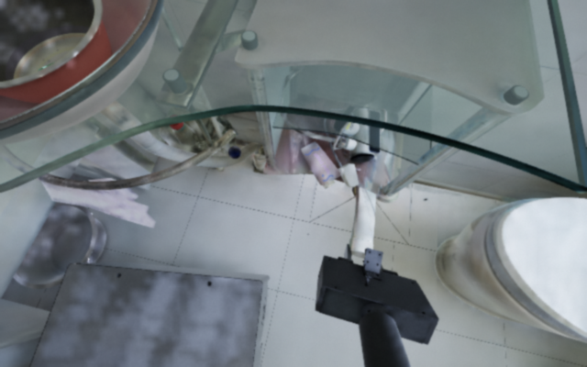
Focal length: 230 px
(1) What distance separates point (245, 366) from the camera? Roughly is fine. Tell me briefly.
Solution: The scene depth at point (245, 366) is 57 cm.
(2) What distance separates the white toilet at pixel (485, 290) from the camera? Roughly is fine. Use a full sentence.
Solution: The scene depth at the white toilet at pixel (485, 290) is 66 cm.
(3) What distance separates point (502, 224) from the camera? Roughly is fine. Tell me briefly.
Solution: The scene depth at point (502, 224) is 59 cm.
(4) What distance separates the pale pink packet at pixel (325, 163) from the camera? Roughly is fine. Use a full sentence.
Solution: The scene depth at the pale pink packet at pixel (325, 163) is 64 cm.
